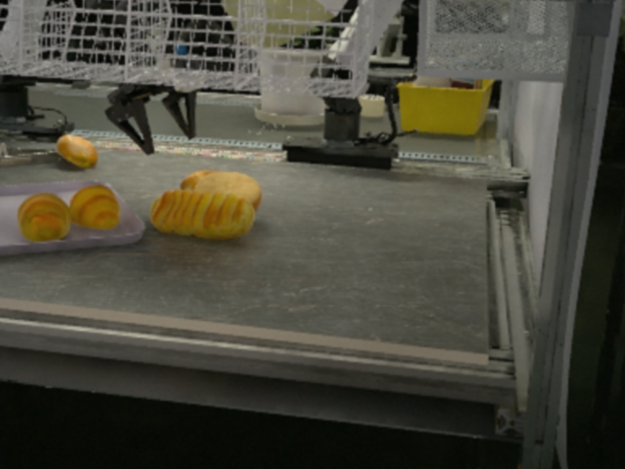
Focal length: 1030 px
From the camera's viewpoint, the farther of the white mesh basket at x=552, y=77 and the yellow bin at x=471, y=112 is the yellow bin.
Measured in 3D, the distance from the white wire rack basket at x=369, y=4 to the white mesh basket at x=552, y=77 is 0.20 metres.
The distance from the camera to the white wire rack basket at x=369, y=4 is 1.05 metres.
